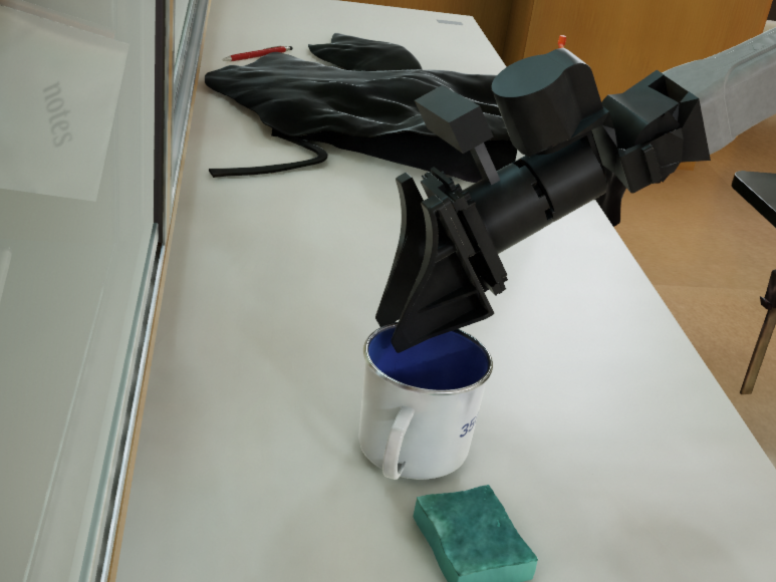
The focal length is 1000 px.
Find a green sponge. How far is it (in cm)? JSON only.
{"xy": [471, 532], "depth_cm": 69.0}
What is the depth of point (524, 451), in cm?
81.3
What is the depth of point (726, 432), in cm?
88.2
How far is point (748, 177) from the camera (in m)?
1.26
